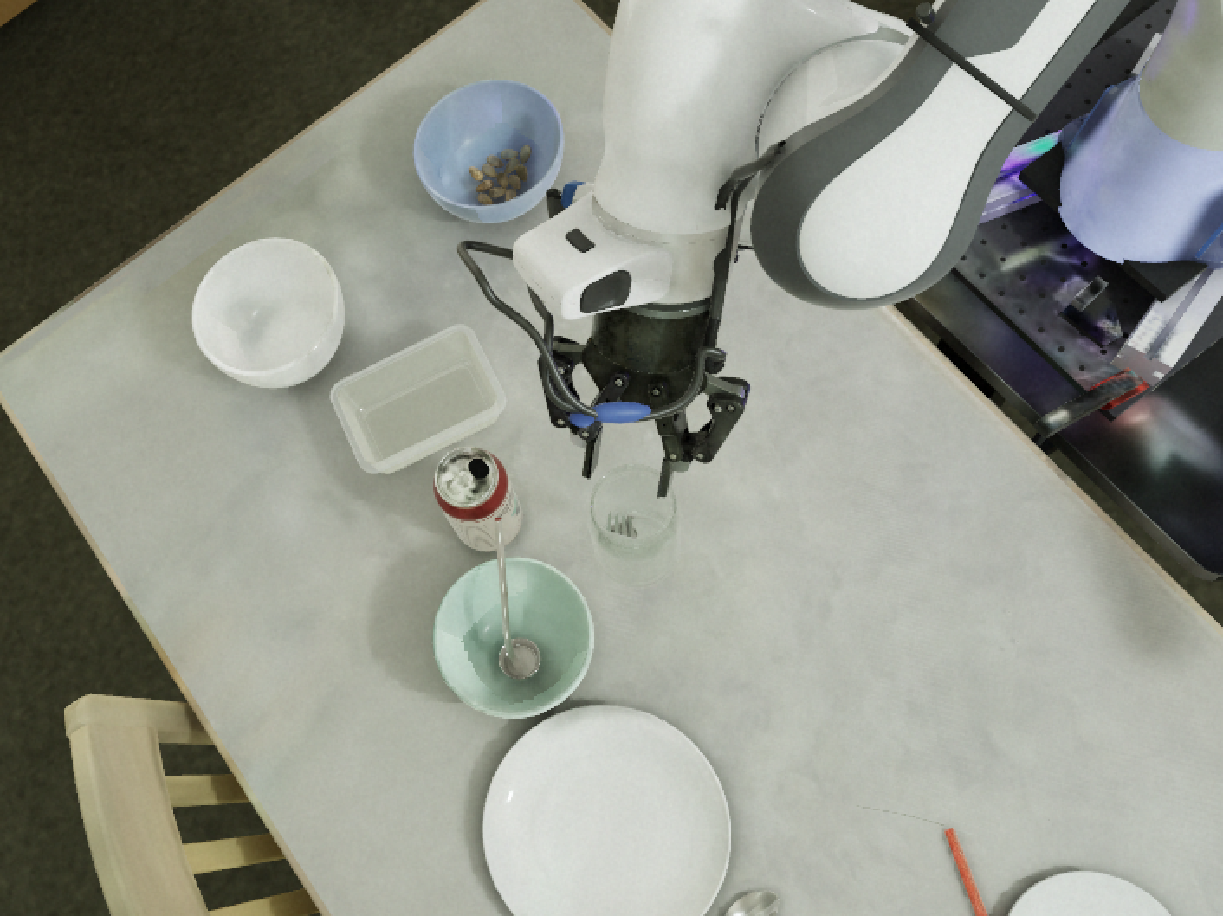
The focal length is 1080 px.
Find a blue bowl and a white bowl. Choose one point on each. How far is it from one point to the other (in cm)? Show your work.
Blue bowl: at (510, 106), depth ≈ 109.9 cm
White bowl: at (290, 288), depth ≈ 110.6 cm
Offset across the image ≈ 29.1 cm
Depth offset = 110.6 − 109.9 = 0.7 cm
Distance = √(offset across the image² + depth offset²) = √(29.1² + 0.7²) = 29.1 cm
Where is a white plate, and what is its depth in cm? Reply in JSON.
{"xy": [591, 847], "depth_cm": 91.5}
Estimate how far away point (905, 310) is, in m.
1.80
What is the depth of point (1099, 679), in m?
0.89
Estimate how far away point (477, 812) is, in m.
0.94
